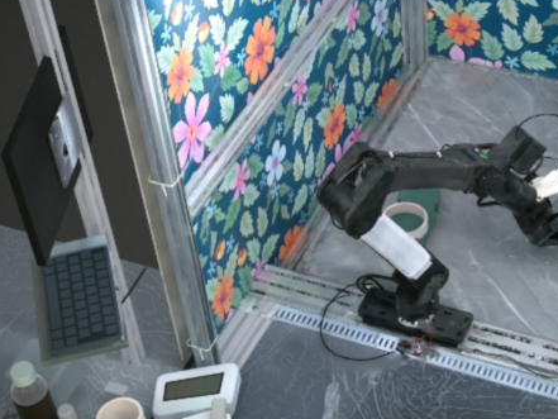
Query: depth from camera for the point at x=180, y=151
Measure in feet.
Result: 6.8 ft.
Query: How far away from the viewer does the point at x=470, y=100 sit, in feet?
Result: 9.2 ft.
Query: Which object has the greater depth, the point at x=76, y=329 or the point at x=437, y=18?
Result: The point at x=437, y=18.
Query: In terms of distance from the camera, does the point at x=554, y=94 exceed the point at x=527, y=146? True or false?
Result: True.
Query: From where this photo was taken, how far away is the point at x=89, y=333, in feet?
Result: 6.3 ft.
